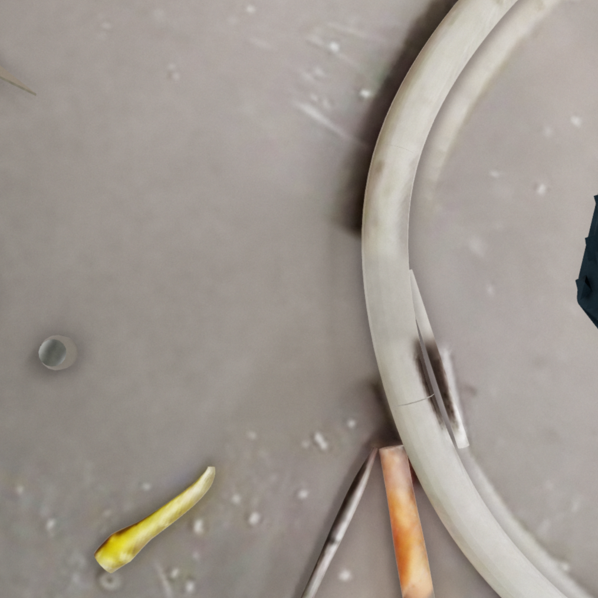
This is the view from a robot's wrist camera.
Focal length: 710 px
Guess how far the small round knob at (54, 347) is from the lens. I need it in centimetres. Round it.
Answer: approx. 13 centimetres
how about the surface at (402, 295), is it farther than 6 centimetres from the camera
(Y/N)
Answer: Y
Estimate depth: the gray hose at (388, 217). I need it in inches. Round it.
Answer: approx. 5 inches
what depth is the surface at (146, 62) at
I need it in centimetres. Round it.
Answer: approx. 15 centimetres
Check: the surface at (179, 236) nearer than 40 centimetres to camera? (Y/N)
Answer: Y
